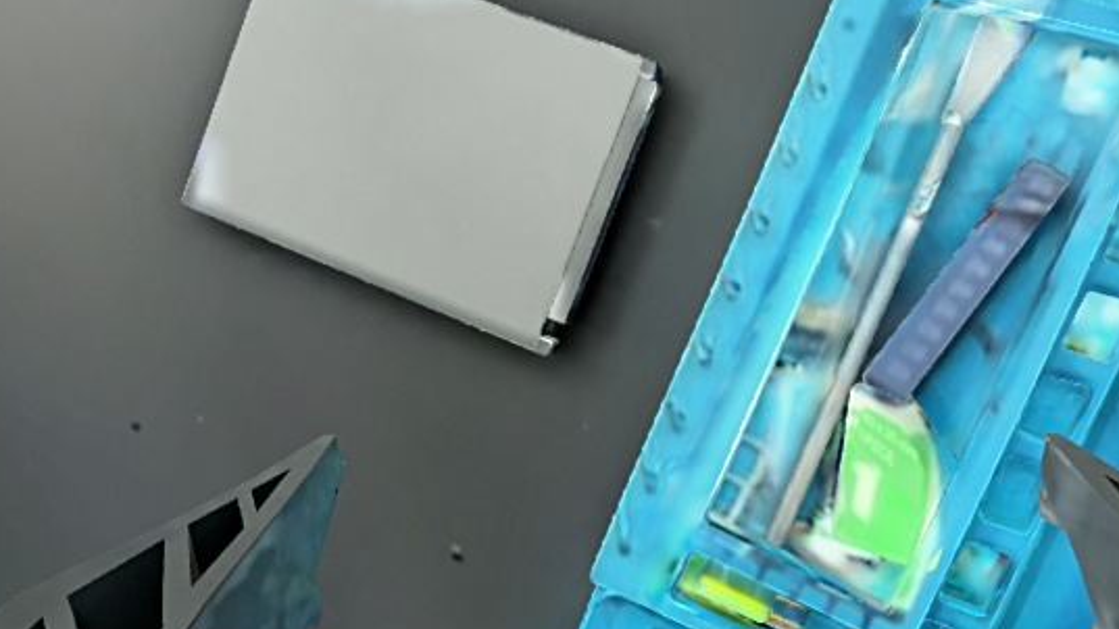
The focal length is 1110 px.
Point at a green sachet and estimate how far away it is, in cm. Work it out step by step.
Position in the image: (892, 509)
Opposite edges: (885, 558), (908, 395)
Size in pixels = √((908 − 885)² + (558 − 395)²) = 165 px
Real size ≈ 3.5 cm
Depth = focal length × real size ÷ size in pixels = 1110 × 3.5 ÷ 165 = 23.5 cm
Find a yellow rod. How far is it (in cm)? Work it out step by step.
Position in the image: (713, 580)
Opposite edges: (700, 573), (804, 625)
Size in pixels = √((804 − 700)² + (625 − 573)²) = 116 px
Real size ≈ 2.5 cm
Depth = focal length × real size ÷ size in pixels = 1110 × 2.5 ÷ 116 = 23.9 cm
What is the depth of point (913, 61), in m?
0.237
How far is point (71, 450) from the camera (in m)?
0.284
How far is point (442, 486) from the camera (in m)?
0.263
